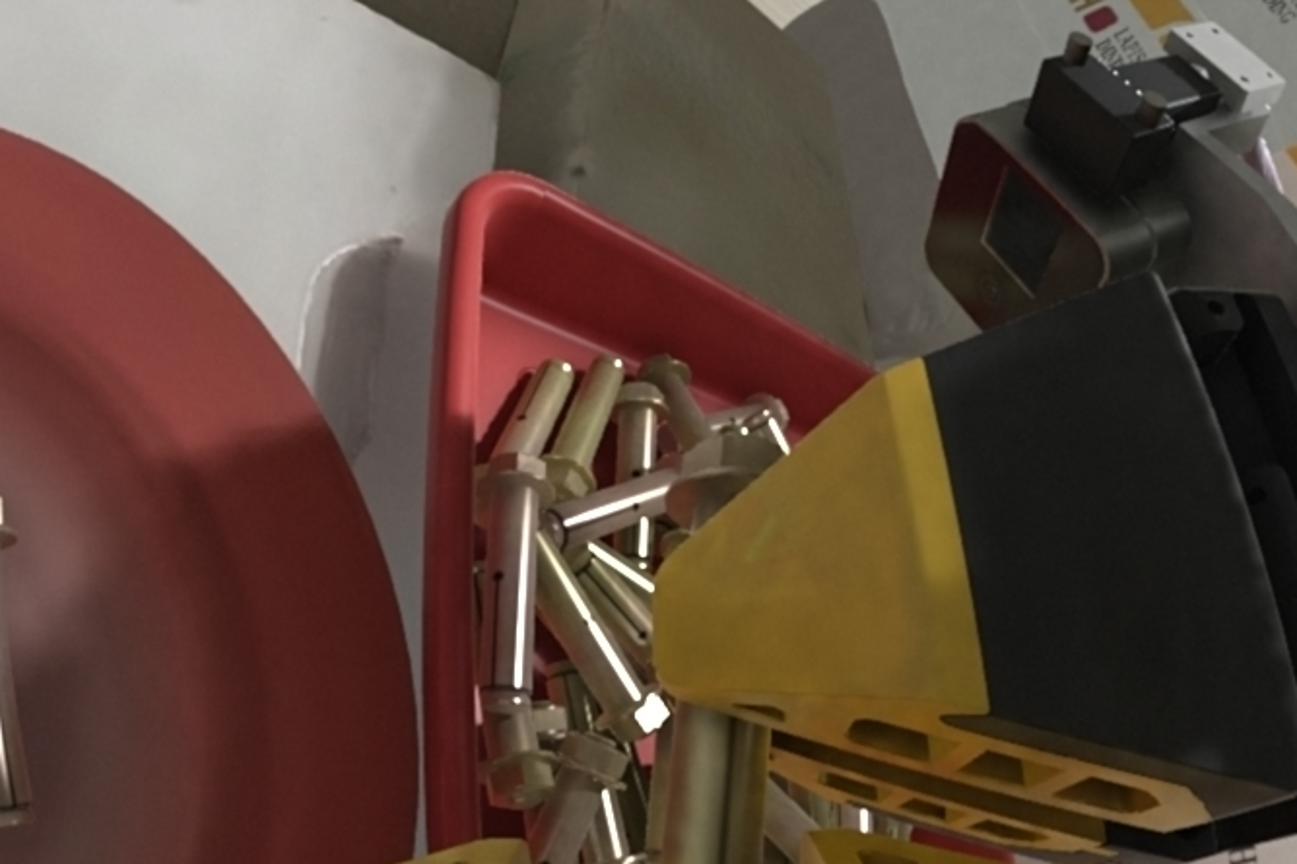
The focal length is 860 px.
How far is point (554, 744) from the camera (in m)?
0.193
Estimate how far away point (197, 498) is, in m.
0.144
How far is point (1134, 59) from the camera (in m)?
0.450
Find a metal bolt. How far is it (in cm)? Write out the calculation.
Location: (727, 771)
Opposite edges: (666, 808), (764, 818)
Size in the image = sqrt((764 - 666)^2 + (818 - 808)^2) = 99 px
True size: about 1.1 cm
Distance = focal length * true size / size in the image = 860 * 1.1 / 99 = 9.6 cm
